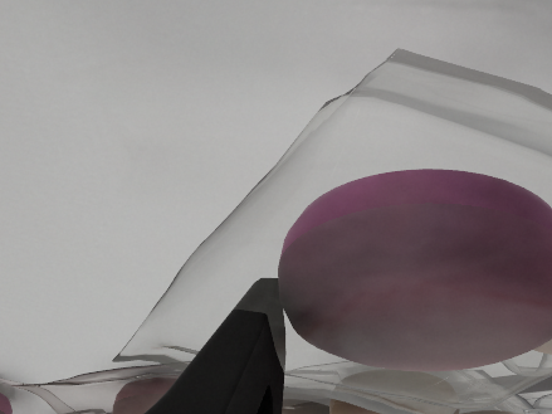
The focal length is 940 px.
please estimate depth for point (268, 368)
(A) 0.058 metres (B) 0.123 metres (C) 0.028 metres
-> (B)
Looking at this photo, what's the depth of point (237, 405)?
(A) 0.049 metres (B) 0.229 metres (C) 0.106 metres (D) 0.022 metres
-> (C)
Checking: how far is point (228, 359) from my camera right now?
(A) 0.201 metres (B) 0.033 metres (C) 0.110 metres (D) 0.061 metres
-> (C)
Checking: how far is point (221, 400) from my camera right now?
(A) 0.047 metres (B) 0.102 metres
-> (B)
